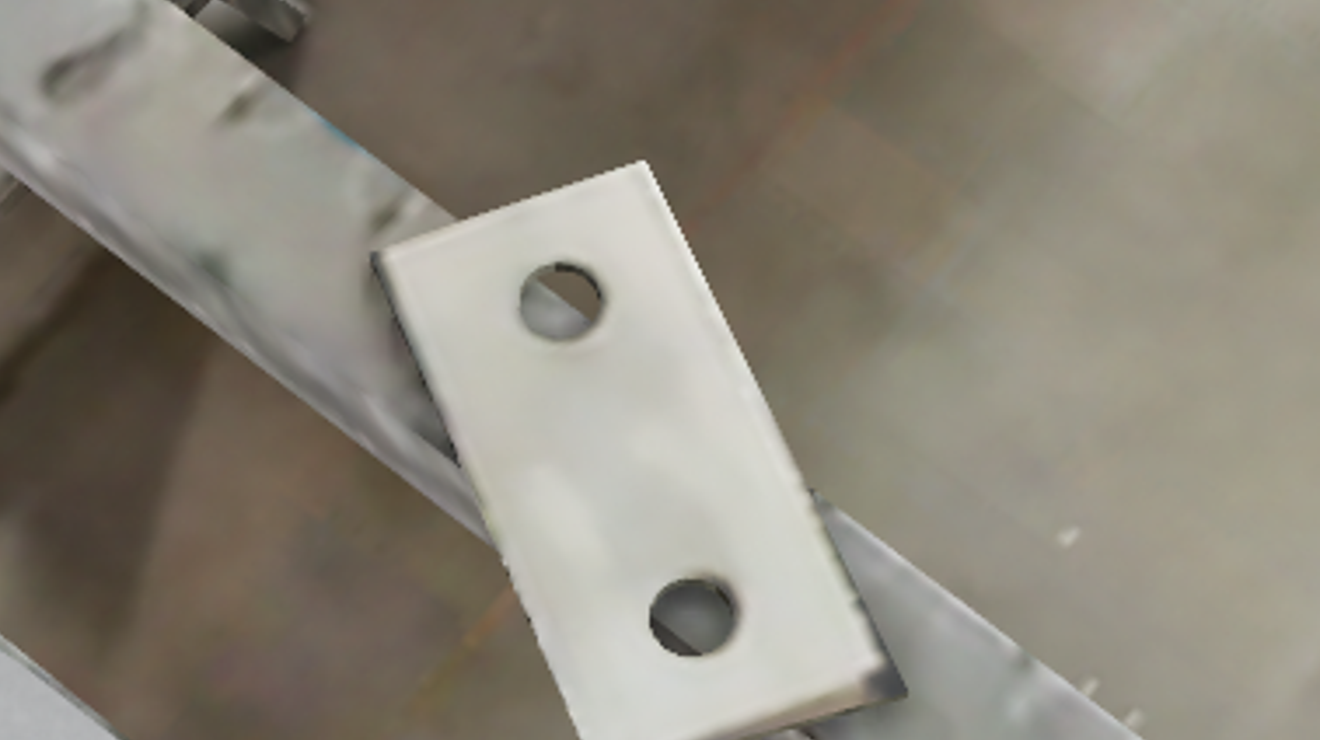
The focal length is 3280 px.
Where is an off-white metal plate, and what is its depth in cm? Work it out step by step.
Position in the image: (640, 396)
Opposite edges: (492, 539), (771, 416)
Apparent span = √((771 − 492)² + (539 − 416)²) = 305 px
Physical span ≈ 5.0 cm
Depth = focal length × physical span ÷ apparent span = 3280 × 5.0 ÷ 305 = 53.8 cm
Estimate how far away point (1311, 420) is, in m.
1.446
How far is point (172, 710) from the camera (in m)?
1.384
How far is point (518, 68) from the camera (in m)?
1.483
